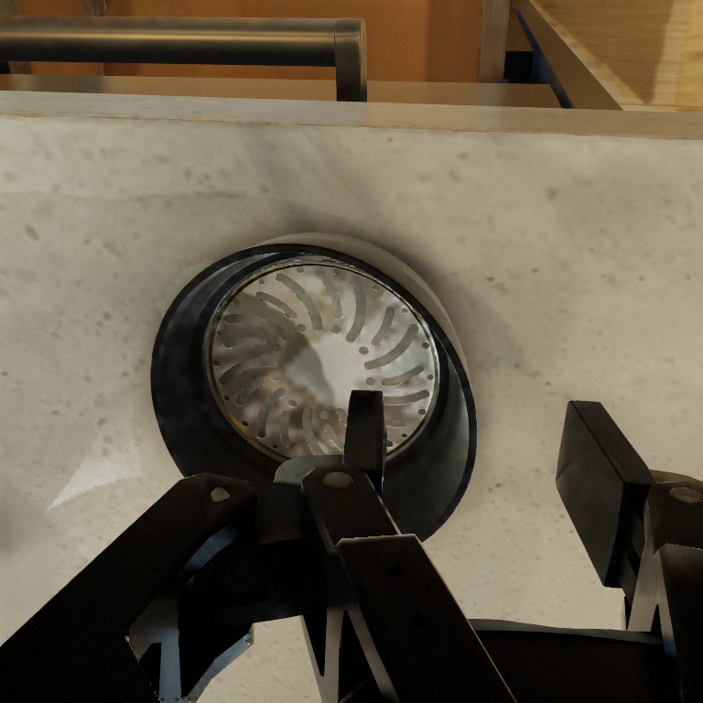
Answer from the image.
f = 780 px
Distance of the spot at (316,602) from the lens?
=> Approximately 4.9 in.
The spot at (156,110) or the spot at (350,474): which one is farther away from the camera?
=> My answer is the spot at (156,110).
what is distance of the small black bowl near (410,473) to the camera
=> Maybe 8.9 in.
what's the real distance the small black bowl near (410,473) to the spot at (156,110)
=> Straight line: 4.9 in.
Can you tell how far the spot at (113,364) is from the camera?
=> It's about 9.5 in away.
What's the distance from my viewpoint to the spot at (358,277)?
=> About 8.5 in.
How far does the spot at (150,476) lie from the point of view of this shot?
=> I'd estimate 10.2 in.
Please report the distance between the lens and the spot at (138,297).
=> About 9.0 in from the camera.
